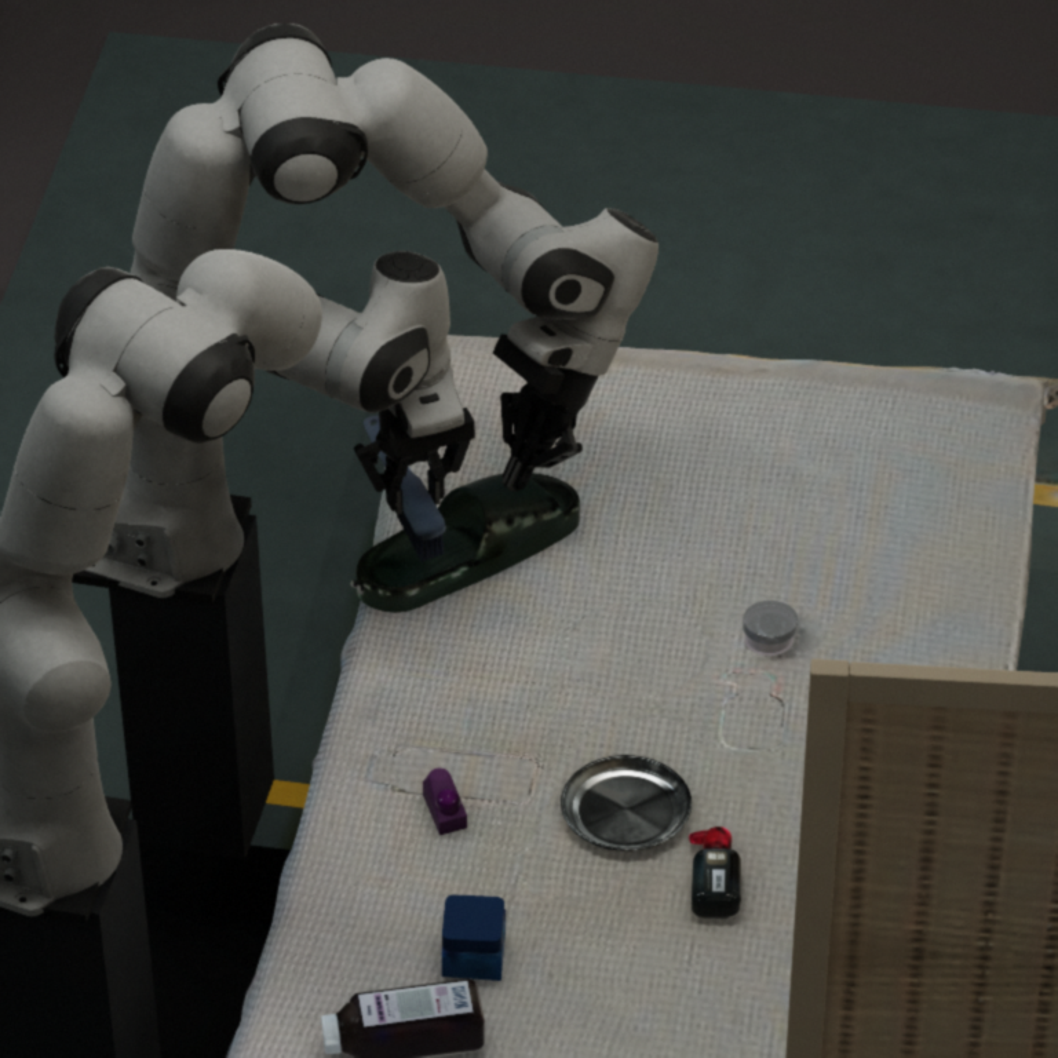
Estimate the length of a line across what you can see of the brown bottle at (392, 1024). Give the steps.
Actual size: about 14.7 cm
Opposite edges: (339, 1031), (483, 1013)
Size in pixels = sqrt((483 - 339)^2 + (1031 - 1013)^2) = 145 px
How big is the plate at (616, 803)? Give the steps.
Actual size: about 14.1 cm
Opposite edges: (561, 803), (691, 803)
Size in pixels = 691 - 561 = 130 px
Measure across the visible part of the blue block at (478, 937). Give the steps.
Actual size: about 6.7 cm
Opposite edges: (442, 936), (505, 938)
Size in pixels = sqrt((505 - 442)^2 + (938 - 936)^2) = 63 px
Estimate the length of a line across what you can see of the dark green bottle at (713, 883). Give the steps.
Actual size: about 5.2 cm
Opposite edges: (691, 883), (740, 883)
Size in pixels = 740 - 691 = 49 px
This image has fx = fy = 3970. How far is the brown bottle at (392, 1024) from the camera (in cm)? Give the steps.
Distance = focal length * actual size / size in pixels = 3970 * 14.7 / 145 = 402.5 cm
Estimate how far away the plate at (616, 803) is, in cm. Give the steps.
Distance = focal length * actual size / size in pixels = 3970 * 14.1 / 130 = 430.6 cm
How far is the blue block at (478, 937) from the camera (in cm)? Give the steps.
Distance = focal length * actual size / size in pixels = 3970 * 6.7 / 63 = 422.2 cm
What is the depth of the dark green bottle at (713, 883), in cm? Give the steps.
Distance = focal length * actual size / size in pixels = 3970 * 5.2 / 49 = 421.3 cm
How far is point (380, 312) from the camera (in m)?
4.235
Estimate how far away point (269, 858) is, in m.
5.031
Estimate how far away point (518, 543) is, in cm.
457.3
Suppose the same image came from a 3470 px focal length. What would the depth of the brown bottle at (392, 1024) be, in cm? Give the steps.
Distance = focal length * actual size / size in pixels = 3470 * 14.7 / 145 = 351.8 cm
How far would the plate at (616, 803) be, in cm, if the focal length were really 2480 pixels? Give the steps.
Distance = focal length * actual size / size in pixels = 2480 * 14.1 / 130 = 269.0 cm
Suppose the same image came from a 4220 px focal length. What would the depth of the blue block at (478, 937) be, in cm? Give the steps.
Distance = focal length * actual size / size in pixels = 4220 * 6.7 / 63 = 448.8 cm
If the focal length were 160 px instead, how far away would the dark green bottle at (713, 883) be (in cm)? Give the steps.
Distance = focal length * actual size / size in pixels = 160 * 5.2 / 49 = 17.0 cm
